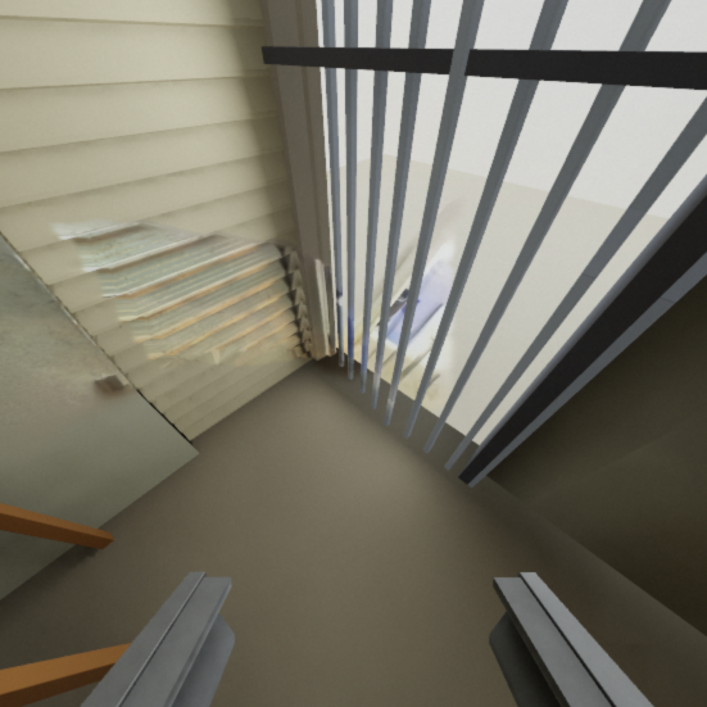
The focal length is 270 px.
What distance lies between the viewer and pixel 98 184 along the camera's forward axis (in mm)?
720

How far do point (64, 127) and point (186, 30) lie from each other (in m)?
0.37

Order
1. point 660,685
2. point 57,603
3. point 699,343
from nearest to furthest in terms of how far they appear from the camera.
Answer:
point 699,343 → point 660,685 → point 57,603

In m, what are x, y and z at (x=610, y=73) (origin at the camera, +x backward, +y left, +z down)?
(-0.416, -0.356, -0.381)

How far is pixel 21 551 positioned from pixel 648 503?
205.3 cm

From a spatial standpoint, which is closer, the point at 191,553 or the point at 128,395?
the point at 128,395

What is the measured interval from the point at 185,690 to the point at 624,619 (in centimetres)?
155.7

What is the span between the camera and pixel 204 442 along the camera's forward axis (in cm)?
133.6

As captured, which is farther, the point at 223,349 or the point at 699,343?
the point at 223,349

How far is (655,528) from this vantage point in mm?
783

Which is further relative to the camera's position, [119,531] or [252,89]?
[119,531]

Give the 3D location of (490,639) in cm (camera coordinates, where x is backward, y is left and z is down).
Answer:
(-7.0, -3.9, 8.3)

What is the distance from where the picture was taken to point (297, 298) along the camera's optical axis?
4.571 feet

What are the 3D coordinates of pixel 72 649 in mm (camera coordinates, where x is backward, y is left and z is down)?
(-807, 941, 999)

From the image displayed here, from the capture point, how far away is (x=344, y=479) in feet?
3.97

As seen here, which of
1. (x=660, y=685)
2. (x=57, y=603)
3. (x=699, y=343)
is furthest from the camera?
(x=57, y=603)

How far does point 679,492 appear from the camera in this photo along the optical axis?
690mm

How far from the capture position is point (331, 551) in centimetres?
100.8

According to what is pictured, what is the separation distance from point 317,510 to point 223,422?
0.69 metres

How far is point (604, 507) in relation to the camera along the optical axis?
869 mm

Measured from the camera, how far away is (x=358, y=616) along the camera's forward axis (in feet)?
2.86

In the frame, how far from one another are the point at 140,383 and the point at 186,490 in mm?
534

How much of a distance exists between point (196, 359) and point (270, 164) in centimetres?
79.8
